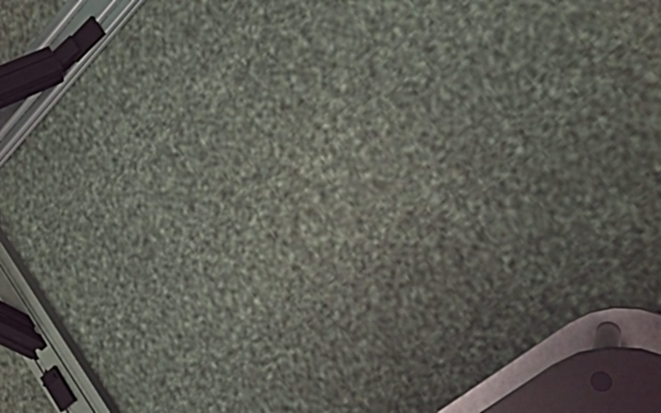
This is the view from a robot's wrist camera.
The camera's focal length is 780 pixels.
* **camera range to the surface at (472, 242) (mm):** 927
* **the surface at (617, 35) depth from viewpoint (mm):** 855
* **depth to the surface at (492, 33) (mm):** 904
* **the surface at (270, 380) depth (from camera) (mm):** 1036
* **estimated depth of the surface at (431, 179) (mm):** 940
